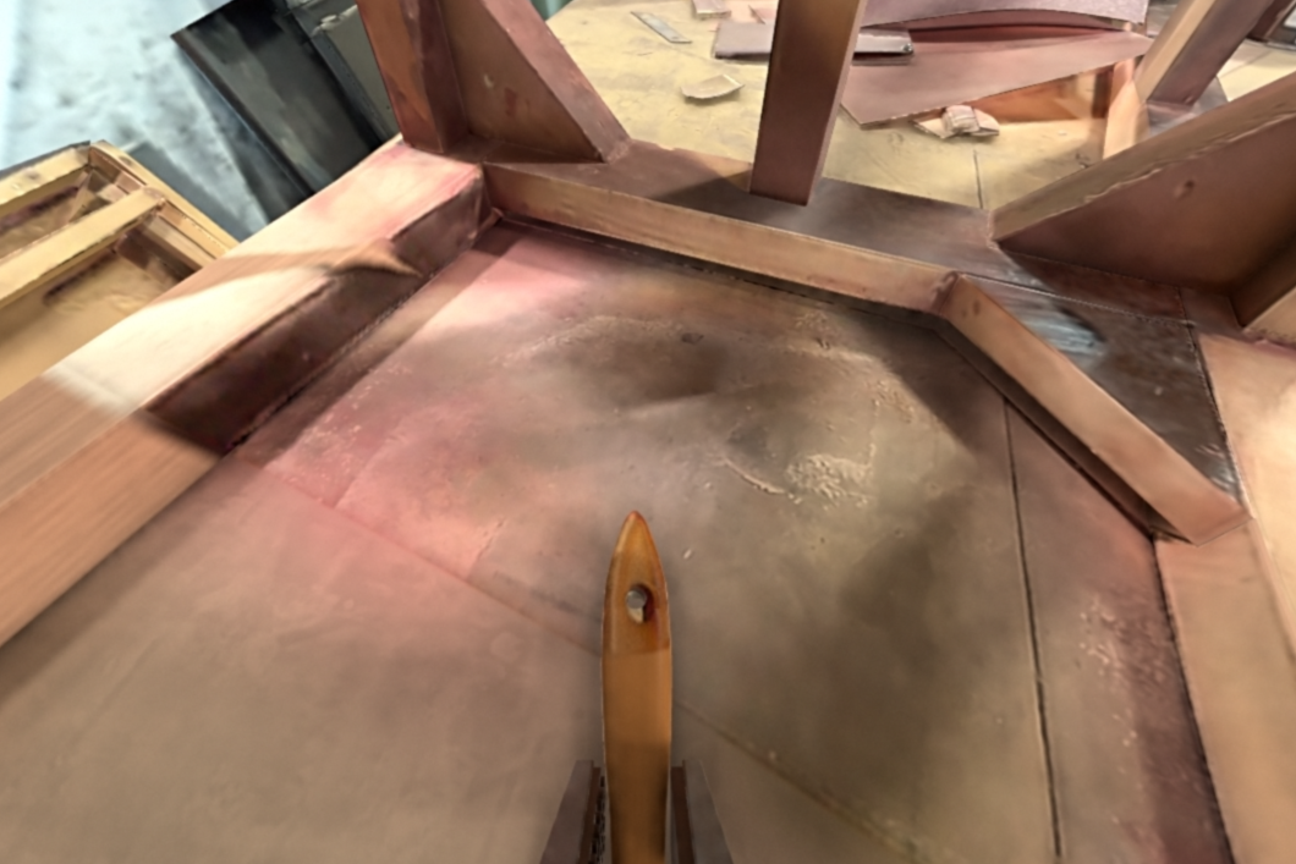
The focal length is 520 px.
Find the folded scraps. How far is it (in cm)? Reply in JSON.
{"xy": [951, 122], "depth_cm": 38.3}
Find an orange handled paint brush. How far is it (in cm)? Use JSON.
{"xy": [642, 772], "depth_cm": 13.1}
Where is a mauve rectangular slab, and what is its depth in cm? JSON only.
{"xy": [729, 34], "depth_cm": 50.4}
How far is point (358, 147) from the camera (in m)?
1.038
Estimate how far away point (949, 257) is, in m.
0.235
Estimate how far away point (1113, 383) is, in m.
0.190
